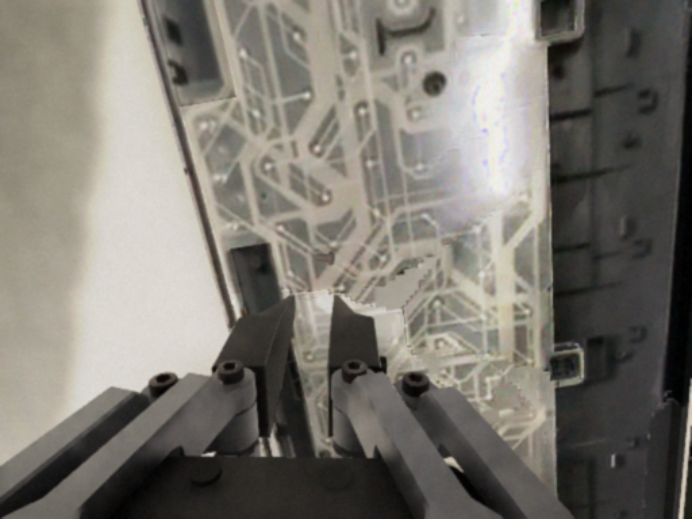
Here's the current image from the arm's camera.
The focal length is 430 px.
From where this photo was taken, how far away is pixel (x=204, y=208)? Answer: It's roughly 17.2 centimeters from the lens.
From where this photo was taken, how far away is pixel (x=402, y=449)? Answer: It's roughly 6.4 centimeters from the lens.
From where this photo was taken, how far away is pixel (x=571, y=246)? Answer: It's roughly 18.1 centimeters from the lens.
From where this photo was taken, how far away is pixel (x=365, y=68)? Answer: It's roughly 15.6 centimeters from the lens.
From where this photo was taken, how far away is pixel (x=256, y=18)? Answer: It's roughly 15.1 centimeters from the lens.
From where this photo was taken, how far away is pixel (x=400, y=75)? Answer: It's roughly 15.7 centimeters from the lens.
